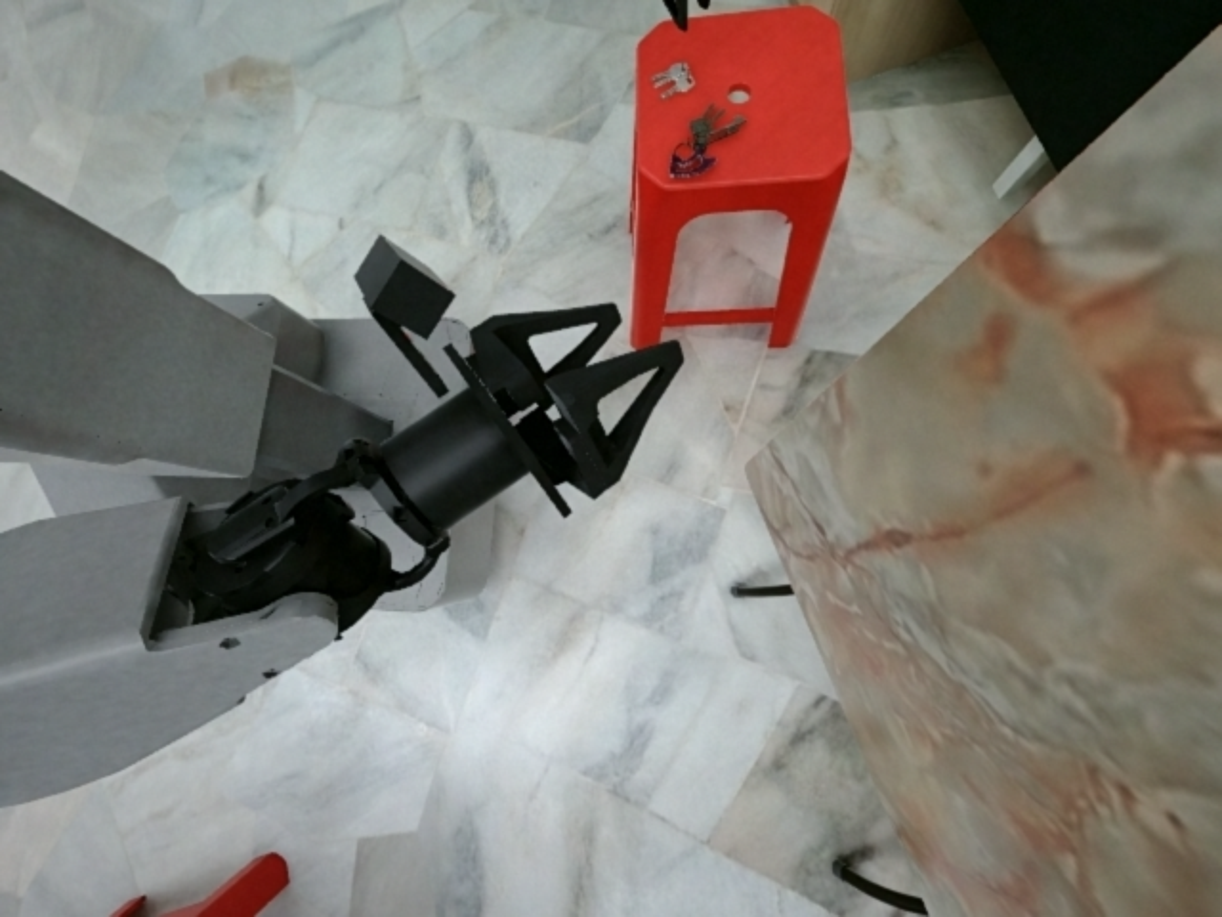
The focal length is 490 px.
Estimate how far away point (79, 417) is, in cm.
37.4
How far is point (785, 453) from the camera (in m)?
0.58
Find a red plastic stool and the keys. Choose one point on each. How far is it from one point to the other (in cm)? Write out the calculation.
Red plastic stool: pixel (787, 130), depth ≈ 64.3 cm
Keys: pixel (705, 128), depth ≈ 64.7 cm
Gap in the image plane ≈ 10.8 cm
Depth gap = 64.7 - 64.3 = 0.4 cm
Total distance = sqrt(gap in the image plane^2 + depth gap^2) = sqrt(10.8^2 + 0.4^2) = 10.8 cm
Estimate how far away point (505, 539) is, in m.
1.03
